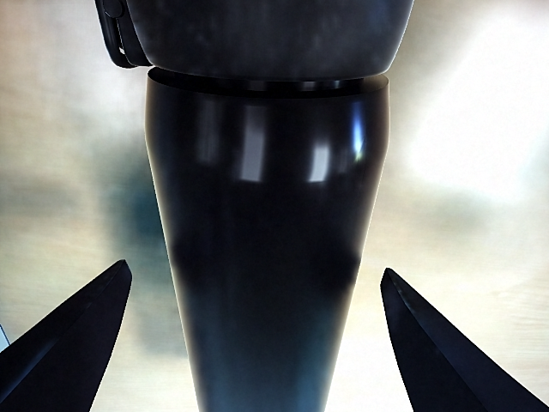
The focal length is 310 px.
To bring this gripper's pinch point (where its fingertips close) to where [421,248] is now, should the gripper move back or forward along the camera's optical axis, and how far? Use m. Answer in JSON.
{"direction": "forward", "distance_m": 0.051}

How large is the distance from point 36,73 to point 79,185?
43 mm

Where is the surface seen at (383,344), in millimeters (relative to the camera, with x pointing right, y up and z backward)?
(72, -91, -204)

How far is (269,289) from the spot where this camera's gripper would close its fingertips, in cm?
3.6

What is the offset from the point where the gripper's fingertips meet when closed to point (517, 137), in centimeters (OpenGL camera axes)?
(10.8, 5.6, -2.1)

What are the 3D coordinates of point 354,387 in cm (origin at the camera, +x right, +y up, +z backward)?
(6.0, -13.5, -23.1)

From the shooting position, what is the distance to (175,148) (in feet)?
0.207

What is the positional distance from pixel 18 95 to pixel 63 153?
23mm

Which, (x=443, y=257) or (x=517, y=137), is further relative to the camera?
(x=443, y=257)

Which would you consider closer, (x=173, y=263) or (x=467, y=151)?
(x=173, y=263)

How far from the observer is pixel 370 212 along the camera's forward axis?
8.1 centimetres

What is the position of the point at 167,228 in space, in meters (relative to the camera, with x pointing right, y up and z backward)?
(-0.028, -0.006, -0.081)

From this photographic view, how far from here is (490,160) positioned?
0.446 ft

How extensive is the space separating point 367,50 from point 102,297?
0.096 metres

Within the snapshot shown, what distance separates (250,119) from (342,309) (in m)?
0.067

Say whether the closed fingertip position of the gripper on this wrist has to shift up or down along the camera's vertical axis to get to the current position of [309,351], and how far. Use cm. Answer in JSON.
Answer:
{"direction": "down", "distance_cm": 1.7}

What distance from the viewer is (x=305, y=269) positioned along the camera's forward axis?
2.92 inches

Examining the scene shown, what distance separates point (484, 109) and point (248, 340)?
124 millimetres

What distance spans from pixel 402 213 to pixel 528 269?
9.3cm

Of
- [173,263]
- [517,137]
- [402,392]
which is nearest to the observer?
[173,263]

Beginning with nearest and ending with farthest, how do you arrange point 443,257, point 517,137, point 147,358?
point 517,137
point 443,257
point 147,358

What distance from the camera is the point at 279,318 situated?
3.22 inches

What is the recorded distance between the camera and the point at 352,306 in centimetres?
18.2

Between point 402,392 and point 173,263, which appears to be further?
point 402,392

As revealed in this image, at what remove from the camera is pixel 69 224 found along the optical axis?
0.138 meters

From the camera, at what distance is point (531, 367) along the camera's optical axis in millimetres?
234

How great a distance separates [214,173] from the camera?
61mm
